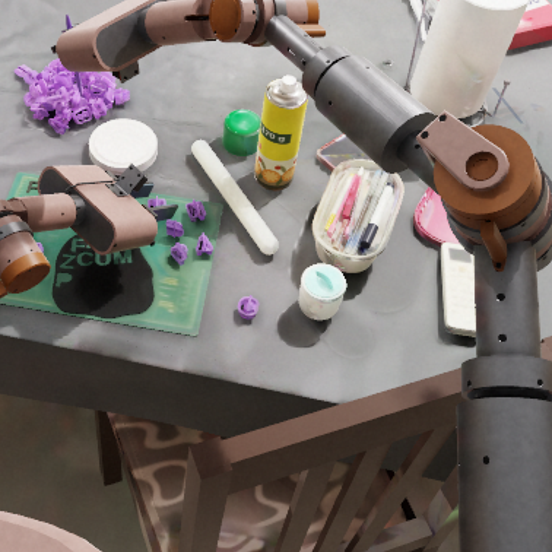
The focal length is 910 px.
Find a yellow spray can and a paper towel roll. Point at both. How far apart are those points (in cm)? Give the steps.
Yellow spray can: pixel (281, 155), depth ≈ 126.1 cm
Paper towel roll: pixel (468, 46), depth ≈ 131.0 cm
Gap in the image plane ≈ 31.6 cm
Depth gap = 131.0 - 126.1 = 4.9 cm
Total distance = √(gap in the image plane² + depth gap²) = √(31.6² + 4.9²) = 32.0 cm
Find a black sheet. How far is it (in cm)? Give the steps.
Position in the image: (127, 281)
Edges: (55, 272), (153, 285)
Apparent size = √((153 - 55)² + (285 - 272)²) = 99 px
Physical size ≈ 13.0 cm
Depth = focal length · physical size / apparent size = 910 · 13.0 / 99 = 119.5 cm
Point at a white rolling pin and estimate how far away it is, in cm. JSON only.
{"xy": [205, 158], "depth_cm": 132.1}
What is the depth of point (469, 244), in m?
0.617
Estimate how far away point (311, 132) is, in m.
1.401
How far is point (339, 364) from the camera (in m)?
1.139
